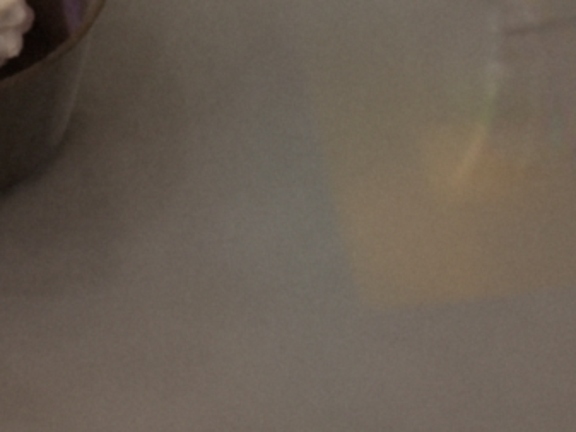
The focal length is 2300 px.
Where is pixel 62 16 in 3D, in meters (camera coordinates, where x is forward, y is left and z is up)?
(1.903, 0.186, 0.165)

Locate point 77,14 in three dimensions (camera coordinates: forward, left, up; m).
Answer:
(1.864, 0.170, 0.163)

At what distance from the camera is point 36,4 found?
1.931 metres

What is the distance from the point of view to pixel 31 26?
1.951m

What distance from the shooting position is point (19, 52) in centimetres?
193.8

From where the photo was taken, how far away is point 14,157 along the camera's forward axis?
5.961ft

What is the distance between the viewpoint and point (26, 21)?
1.893 meters

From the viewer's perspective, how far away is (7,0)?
182.6cm

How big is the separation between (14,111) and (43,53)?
0.734ft

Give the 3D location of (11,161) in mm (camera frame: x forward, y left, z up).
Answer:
(1819, 219, 43)

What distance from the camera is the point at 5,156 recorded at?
1.802 metres

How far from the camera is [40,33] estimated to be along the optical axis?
6.392 feet

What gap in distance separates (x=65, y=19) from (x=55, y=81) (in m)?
0.179

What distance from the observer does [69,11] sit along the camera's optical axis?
1885 millimetres

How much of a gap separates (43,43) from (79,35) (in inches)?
10.45
